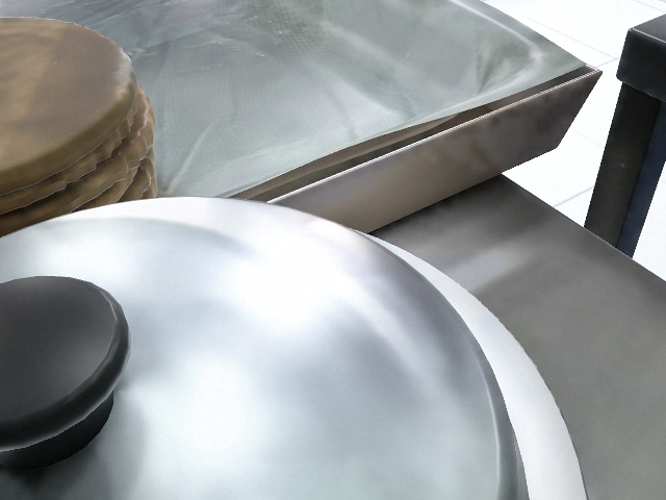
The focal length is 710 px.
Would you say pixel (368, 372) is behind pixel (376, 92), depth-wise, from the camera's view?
nope
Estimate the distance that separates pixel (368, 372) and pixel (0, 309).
6.7 cm
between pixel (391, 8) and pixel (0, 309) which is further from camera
pixel (391, 8)
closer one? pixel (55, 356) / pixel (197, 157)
pixel (55, 356)
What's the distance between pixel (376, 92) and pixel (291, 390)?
23.0 cm
